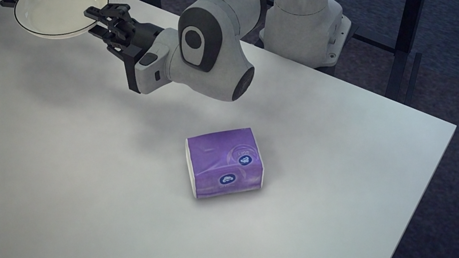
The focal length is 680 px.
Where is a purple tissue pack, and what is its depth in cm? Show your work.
Pixel: (221, 150)
Opposite edges: (188, 168), (261, 156)
Size in pixels = √((261 − 188)² + (168 − 156)²) = 74 px
True size ≈ 12.8 cm
Depth = focal length × true size ÷ size in pixels = 680 × 12.8 ÷ 74 = 117.6 cm
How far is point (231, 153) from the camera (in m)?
1.191
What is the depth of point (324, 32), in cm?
140.6
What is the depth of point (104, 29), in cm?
130.9
